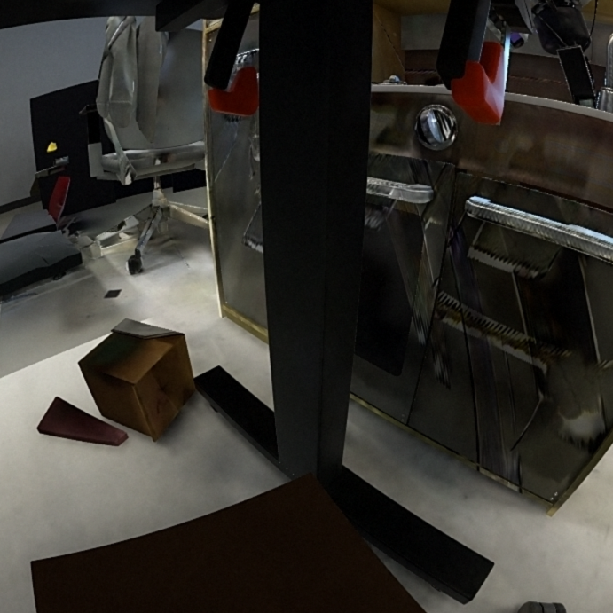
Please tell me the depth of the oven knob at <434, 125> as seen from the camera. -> 35.7 cm.
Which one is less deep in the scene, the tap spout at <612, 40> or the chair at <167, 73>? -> The tap spout.
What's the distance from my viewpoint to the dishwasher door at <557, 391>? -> 36.7 cm.
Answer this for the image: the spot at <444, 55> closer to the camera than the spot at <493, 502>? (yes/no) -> Yes.
